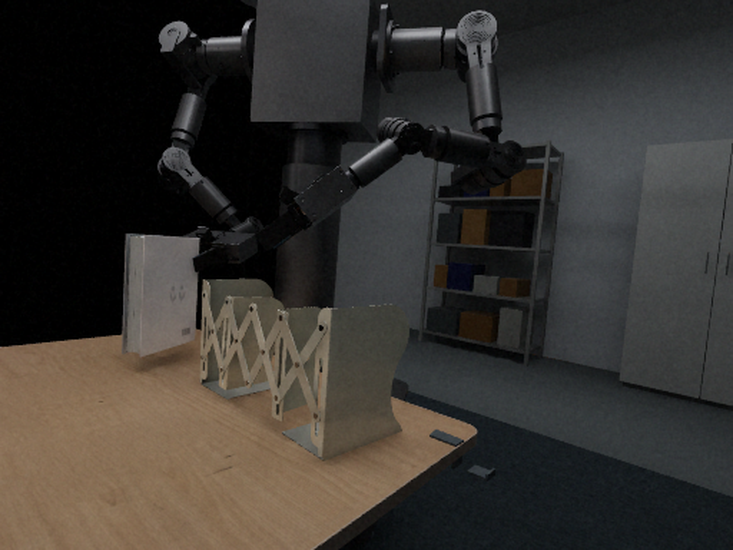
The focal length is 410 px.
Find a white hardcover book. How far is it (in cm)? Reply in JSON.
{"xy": [166, 305], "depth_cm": 75.5}
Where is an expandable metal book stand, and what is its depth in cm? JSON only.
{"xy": [299, 345], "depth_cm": 54.2}
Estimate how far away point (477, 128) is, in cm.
85.6
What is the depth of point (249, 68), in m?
1.027
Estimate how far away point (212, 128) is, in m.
2.062
